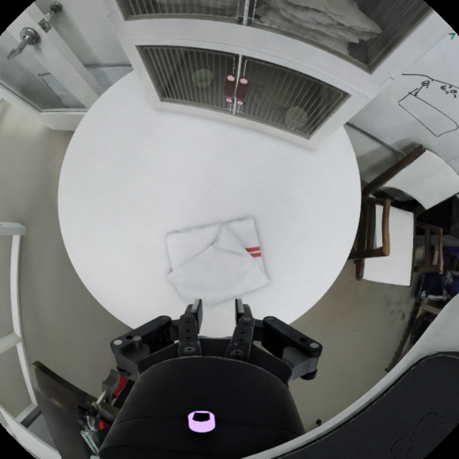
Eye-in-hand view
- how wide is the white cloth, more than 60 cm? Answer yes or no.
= No
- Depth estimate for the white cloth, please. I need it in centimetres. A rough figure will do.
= 49
